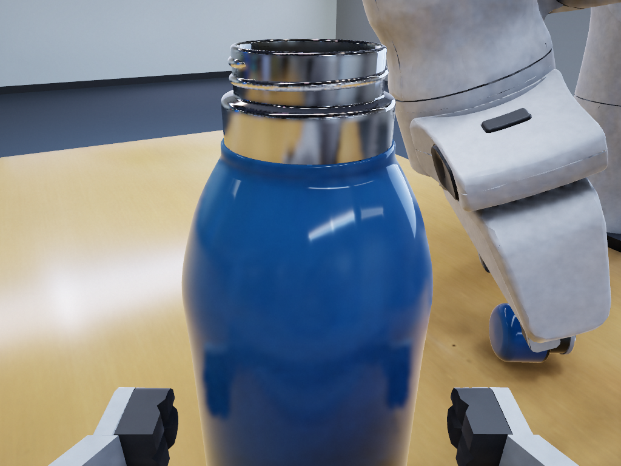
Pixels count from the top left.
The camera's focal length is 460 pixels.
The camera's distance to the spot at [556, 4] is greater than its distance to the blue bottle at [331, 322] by 157 mm.
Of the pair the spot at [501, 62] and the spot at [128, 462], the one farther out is the spot at [501, 62].
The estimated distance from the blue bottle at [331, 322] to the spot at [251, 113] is 46 mm.
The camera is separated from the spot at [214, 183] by 106 mm.
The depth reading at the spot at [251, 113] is 92 mm.
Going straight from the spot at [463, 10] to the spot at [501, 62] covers 31 mm.
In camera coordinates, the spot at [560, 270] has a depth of 209 mm.
